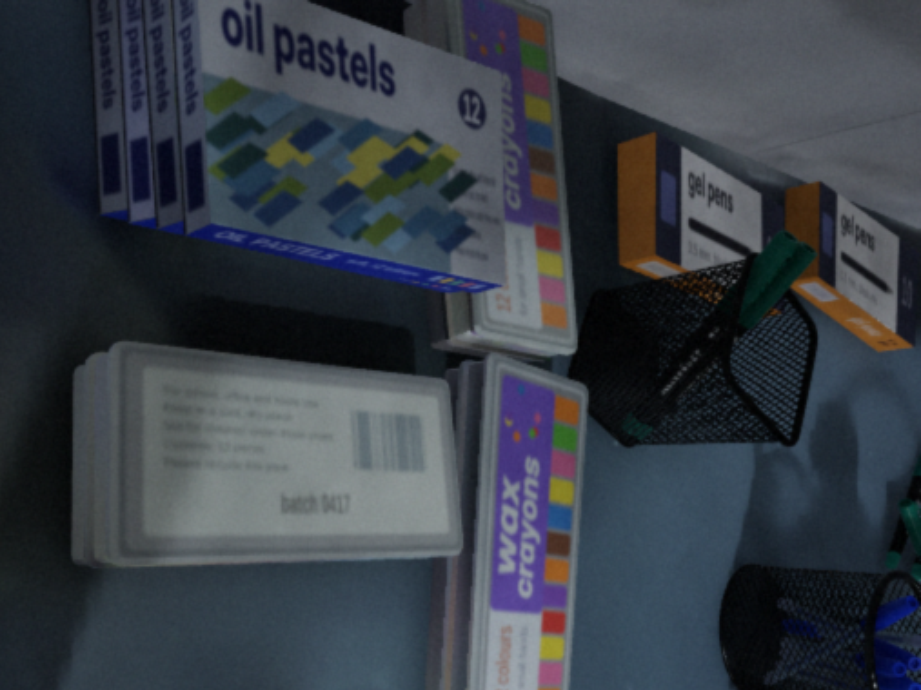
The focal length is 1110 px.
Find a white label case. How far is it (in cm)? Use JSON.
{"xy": [264, 447], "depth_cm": 41.5}
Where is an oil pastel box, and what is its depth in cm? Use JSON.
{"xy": [371, 135], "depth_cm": 42.0}
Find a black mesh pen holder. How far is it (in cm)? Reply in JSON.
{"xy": [609, 320], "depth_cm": 60.8}
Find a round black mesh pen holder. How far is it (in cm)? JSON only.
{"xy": [740, 638], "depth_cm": 69.3}
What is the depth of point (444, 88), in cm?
45.1
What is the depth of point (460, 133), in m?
0.455
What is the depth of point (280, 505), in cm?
41.7
